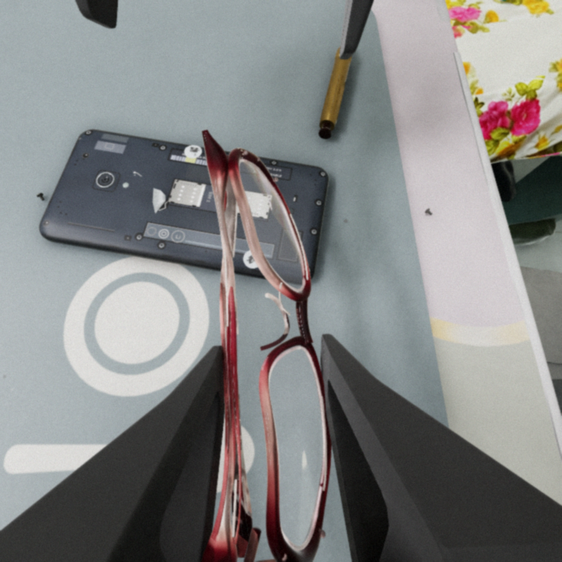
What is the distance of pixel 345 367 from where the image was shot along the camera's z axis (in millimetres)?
85

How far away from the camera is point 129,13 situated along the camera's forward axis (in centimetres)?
24.8

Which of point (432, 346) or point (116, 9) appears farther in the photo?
point (432, 346)

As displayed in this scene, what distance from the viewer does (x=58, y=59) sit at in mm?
232

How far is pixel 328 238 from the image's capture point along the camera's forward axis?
19.6cm

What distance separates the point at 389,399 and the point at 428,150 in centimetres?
20.0

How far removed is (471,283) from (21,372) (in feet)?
0.786

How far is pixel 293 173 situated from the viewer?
19.9 cm

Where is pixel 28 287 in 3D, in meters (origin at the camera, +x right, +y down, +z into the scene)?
(-0.134, 0.004, 0.181)

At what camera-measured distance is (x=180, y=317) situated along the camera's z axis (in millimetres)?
179

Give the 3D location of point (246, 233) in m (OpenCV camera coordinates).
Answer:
(-0.011, -0.015, 0.109)

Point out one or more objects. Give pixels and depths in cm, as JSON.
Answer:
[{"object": "gold precision screwdriver", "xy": [336, 88], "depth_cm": 21.8}, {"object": "red framed glasses", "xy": [304, 398], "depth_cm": 10.4}]

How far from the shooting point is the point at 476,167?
0.218 metres

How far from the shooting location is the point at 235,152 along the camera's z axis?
121 mm

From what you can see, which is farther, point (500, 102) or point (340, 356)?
point (500, 102)

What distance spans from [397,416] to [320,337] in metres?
0.114

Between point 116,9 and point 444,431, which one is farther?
point 116,9

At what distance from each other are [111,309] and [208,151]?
106 millimetres
